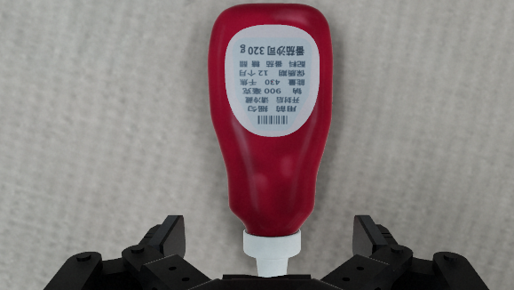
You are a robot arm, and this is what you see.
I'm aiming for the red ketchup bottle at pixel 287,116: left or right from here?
Right
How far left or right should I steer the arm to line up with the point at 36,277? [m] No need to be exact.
Left: 0.18 m
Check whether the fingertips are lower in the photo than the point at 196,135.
Yes
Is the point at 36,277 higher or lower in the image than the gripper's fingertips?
Lower
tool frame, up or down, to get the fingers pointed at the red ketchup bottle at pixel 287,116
Up
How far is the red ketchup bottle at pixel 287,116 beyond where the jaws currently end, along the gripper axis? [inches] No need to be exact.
2 in
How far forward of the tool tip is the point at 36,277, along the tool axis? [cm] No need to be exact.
7 cm
